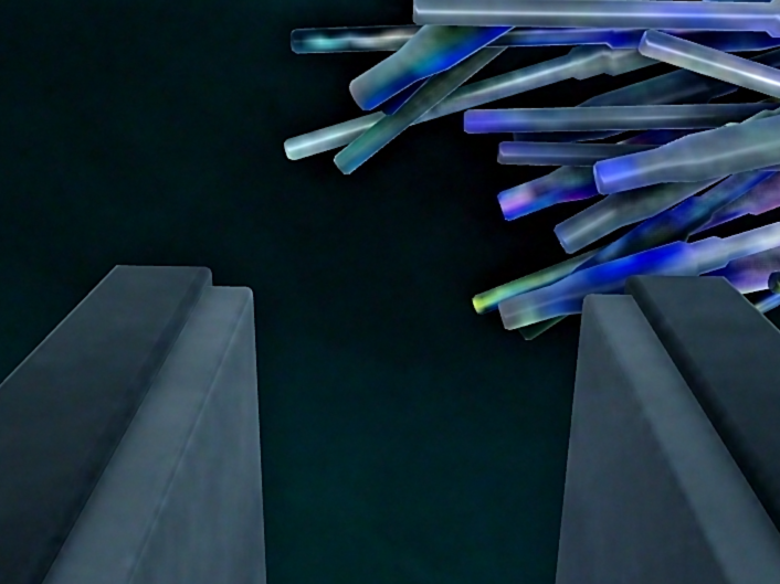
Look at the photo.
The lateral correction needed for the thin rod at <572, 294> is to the right.
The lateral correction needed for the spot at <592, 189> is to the right.
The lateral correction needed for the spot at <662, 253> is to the right.
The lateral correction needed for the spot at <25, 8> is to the left.
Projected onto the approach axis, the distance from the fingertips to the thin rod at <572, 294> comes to 0.025 m.
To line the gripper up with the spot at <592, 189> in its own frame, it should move 0.018 m to the right and 0.012 m up.
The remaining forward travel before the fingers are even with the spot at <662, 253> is 0.026 m.
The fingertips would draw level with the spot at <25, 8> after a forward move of 0.038 m.
